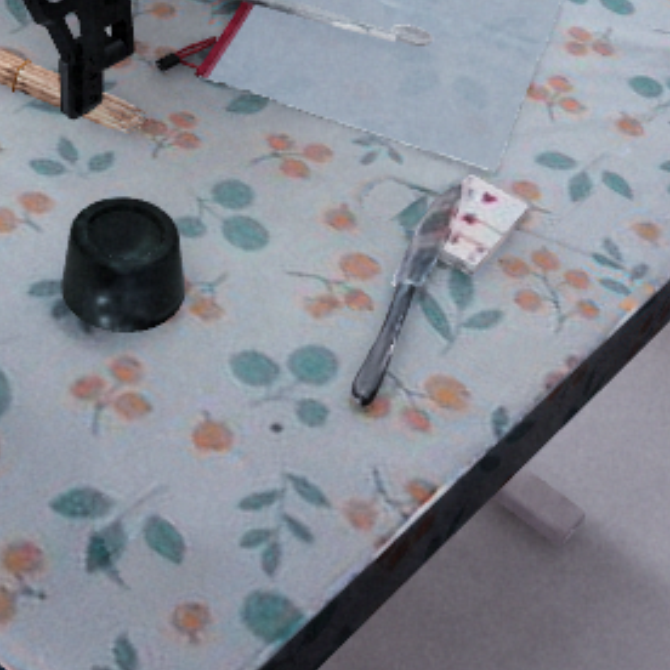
(1) I'm curious how wide the dark cup is. (in cm)
Solution: 6.9
(2) Identify the one closer to the camera: the dark cup or the zip bag.
Solution: dark cup
